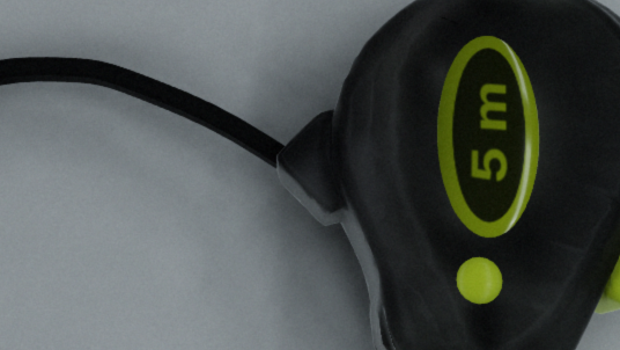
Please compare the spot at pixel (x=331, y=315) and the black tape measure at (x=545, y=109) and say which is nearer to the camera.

black tape measure at (x=545, y=109)

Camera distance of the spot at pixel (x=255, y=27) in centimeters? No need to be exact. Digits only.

21

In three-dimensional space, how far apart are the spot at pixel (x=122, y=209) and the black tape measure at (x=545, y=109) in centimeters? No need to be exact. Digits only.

9

